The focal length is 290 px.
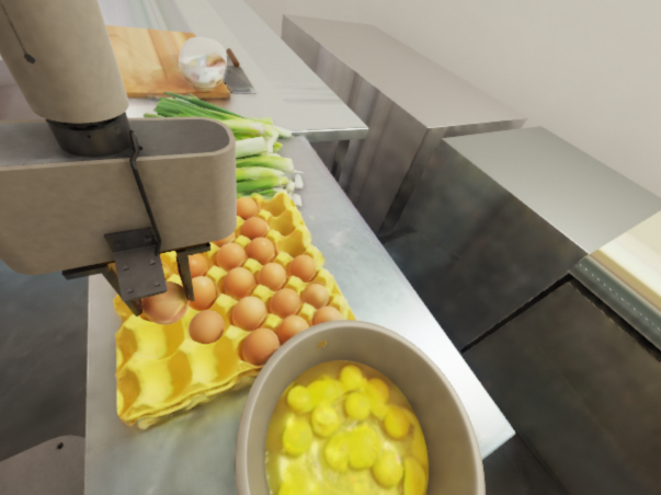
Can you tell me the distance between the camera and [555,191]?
927mm

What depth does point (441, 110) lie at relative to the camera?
46.90 inches

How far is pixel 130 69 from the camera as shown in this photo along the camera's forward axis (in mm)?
834

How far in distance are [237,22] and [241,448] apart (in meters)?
1.742

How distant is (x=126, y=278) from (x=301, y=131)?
74.2cm

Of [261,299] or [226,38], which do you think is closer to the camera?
[261,299]

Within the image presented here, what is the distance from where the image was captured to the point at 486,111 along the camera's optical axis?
1300mm

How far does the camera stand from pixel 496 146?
41.91 inches

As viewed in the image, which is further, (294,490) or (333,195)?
(333,195)

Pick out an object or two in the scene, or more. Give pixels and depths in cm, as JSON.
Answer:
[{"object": "brown egg", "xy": [276, 281], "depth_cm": 41.6}, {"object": "leek", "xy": [271, 180], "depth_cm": 57.9}]

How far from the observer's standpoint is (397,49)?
1.689 metres

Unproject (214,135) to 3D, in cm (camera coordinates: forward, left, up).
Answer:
(19.4, 7.8, 7.5)

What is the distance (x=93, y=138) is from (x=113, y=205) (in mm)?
41

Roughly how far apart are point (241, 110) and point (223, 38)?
0.619 m

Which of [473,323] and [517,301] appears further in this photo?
[473,323]

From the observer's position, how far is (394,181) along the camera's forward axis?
1.264 metres

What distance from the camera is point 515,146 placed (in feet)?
3.621

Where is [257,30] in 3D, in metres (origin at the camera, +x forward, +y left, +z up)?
(1.381, 0.350, 1.040)
